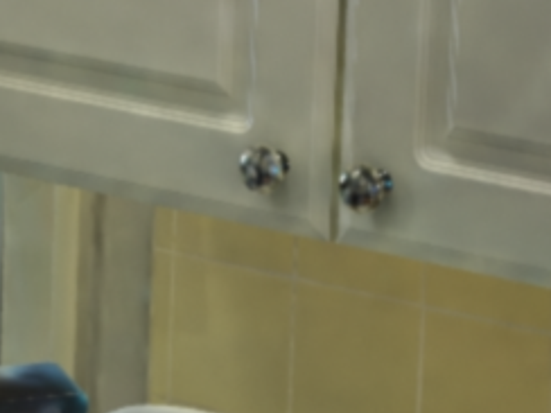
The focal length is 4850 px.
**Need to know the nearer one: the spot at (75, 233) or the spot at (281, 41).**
the spot at (281, 41)

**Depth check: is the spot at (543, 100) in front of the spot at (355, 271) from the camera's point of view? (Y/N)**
Y

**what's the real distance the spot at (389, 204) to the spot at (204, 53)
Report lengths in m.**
~0.16 m

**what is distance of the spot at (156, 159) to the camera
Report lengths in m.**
~3.09 m

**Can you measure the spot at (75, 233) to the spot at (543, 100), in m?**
~0.71 m

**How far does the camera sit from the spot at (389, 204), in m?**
~2.98 m

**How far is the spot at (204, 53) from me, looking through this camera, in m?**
~3.05 m

